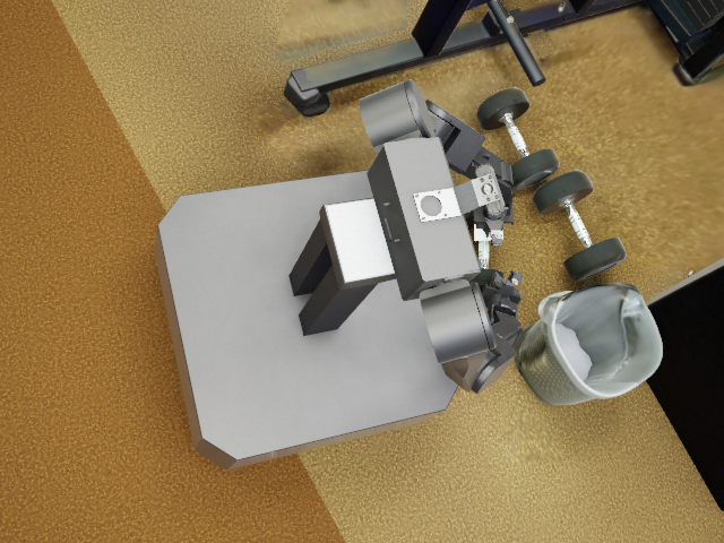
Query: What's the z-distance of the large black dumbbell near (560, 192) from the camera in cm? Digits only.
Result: 229
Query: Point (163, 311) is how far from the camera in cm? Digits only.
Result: 206
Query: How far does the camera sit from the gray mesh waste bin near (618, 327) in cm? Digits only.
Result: 216
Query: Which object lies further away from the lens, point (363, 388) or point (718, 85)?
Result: point (718, 85)
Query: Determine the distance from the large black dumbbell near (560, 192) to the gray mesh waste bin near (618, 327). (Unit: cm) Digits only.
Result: 40
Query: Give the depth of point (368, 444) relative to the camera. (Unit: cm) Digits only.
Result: 208
